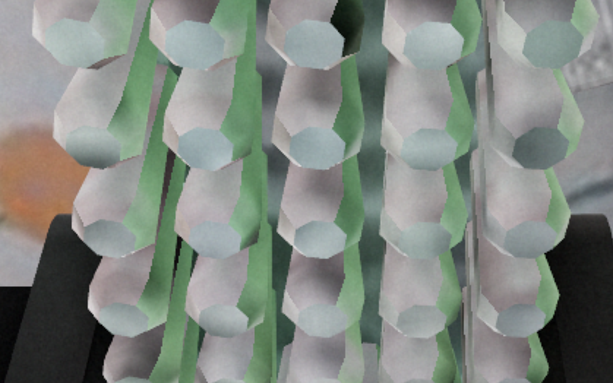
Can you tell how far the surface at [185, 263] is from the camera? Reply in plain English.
It's about 3.5 in away.
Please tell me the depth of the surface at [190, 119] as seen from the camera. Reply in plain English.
Looks like 2.7 in.
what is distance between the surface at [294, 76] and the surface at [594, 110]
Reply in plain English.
Straight line: 4.2 in.
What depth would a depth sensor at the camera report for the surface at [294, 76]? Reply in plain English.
About 2.8 in from the camera.
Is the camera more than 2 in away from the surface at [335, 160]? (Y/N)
Y
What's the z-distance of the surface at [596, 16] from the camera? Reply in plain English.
Roughly 2.5 in.
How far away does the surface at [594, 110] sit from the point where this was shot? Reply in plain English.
Depth: 6.7 in.
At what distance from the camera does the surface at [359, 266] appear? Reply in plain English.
3.1 in.
